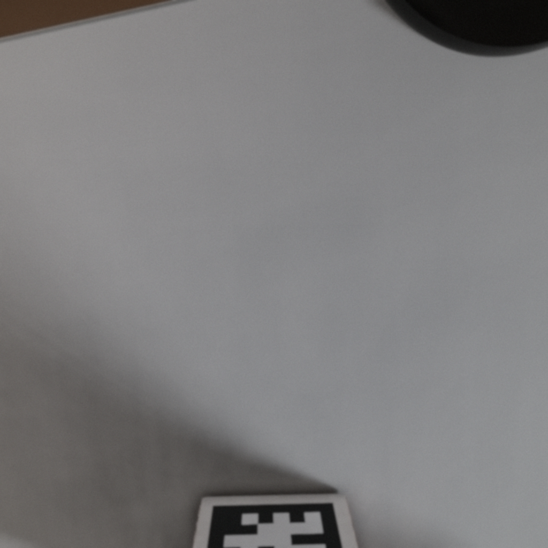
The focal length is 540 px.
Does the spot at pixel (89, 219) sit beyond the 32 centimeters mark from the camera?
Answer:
Nope
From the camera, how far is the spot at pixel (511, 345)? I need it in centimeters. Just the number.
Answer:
14.3
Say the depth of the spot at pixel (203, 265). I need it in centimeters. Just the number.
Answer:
13.6
